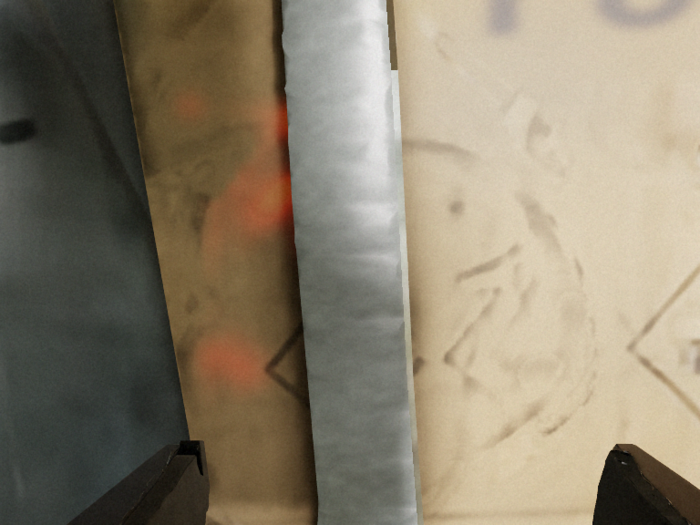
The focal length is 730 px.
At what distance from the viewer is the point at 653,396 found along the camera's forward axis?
0.17 meters

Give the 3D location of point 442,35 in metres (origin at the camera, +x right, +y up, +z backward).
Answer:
(0.019, 0.047, -0.152)

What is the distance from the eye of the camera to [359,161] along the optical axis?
14.8 cm

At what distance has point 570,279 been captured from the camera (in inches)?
6.44

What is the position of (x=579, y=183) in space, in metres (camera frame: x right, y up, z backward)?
(0.050, 0.017, -0.158)

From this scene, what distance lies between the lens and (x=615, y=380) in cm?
16.9

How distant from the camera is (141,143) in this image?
0.16 meters

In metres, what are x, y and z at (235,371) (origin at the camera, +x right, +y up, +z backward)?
(-0.027, -0.026, -0.172)

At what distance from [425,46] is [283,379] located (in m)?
0.08

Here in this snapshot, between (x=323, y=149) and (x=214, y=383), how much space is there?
0.06m

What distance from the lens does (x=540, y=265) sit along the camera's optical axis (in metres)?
0.16

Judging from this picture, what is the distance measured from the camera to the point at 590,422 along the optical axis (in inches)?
6.77

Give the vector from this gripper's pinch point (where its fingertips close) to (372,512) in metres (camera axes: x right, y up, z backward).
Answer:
(-0.001, -0.028, -0.071)

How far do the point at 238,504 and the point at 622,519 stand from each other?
11.6cm

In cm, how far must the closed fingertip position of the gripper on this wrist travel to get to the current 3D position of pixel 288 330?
7.5

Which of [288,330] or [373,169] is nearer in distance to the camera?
[373,169]

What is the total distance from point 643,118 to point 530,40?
2.9 cm

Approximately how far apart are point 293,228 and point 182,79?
0.129 feet

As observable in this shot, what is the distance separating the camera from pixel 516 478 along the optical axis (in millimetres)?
176

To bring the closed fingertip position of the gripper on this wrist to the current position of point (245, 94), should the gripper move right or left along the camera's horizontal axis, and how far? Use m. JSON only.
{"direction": "left", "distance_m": 0.029}

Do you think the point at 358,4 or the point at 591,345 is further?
the point at 591,345

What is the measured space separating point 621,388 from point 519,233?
4.5 cm

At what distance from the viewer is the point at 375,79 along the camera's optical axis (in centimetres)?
14.3

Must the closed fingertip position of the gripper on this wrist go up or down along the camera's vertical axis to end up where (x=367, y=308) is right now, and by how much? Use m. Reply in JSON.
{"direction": "up", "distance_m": 0.020}
